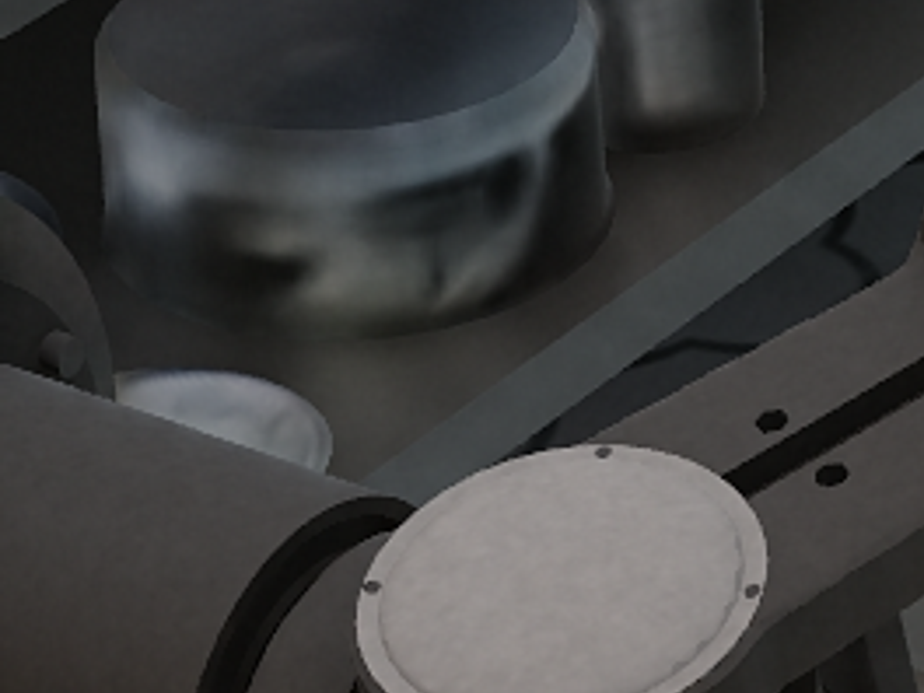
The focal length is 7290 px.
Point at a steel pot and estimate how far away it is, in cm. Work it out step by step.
Position in the image: (316, 78)
Endpoints: (102, 139), (601, 117)
Span in the image = √((601 - 102)² + (139 - 117)²) = 499 px
True span ≈ 26.9 cm
Distance from the camera = focal length × true span / span in the image = 7290 × 26.9 / 499 = 393.0 cm
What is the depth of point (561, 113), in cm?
392.2
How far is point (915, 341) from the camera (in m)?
1.584
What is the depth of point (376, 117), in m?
3.865
